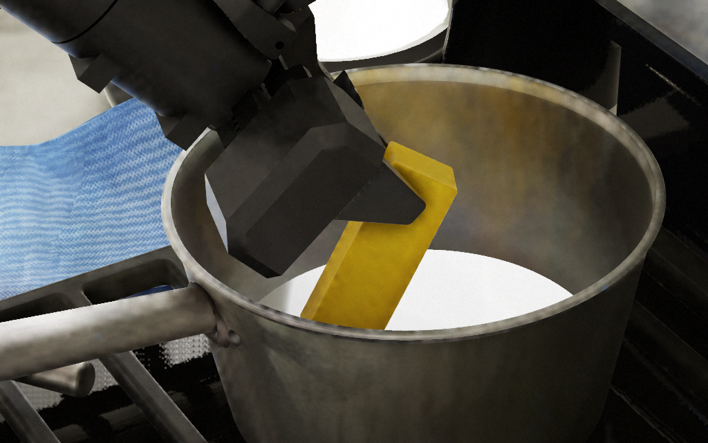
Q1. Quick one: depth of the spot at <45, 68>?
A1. Approx. 1306 mm.

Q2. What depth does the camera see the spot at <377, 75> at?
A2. Approx. 1026 mm.

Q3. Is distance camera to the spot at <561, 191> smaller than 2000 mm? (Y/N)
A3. Y.

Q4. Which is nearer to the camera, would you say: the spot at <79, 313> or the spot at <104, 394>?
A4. The spot at <79, 313>.

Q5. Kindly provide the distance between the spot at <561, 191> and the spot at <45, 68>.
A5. Approx. 387 mm.

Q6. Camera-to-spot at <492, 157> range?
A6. Approx. 1033 mm.

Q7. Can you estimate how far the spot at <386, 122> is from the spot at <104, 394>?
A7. Approx. 172 mm.

